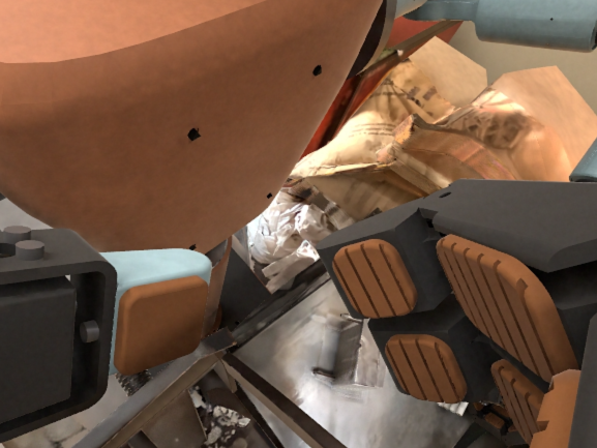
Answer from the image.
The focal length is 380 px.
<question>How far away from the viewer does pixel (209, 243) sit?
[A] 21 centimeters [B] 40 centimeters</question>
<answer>B</answer>
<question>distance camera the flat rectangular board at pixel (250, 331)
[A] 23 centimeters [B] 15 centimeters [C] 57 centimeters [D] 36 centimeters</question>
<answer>C</answer>
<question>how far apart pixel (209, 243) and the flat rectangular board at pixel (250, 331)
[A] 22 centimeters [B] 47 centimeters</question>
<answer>A</answer>
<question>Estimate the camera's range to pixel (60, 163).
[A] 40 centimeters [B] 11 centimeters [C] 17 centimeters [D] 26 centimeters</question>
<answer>C</answer>
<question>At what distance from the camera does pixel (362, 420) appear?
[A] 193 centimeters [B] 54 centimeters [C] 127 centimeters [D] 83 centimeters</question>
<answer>B</answer>
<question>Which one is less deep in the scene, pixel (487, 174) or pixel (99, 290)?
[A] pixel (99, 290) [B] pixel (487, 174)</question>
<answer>A</answer>
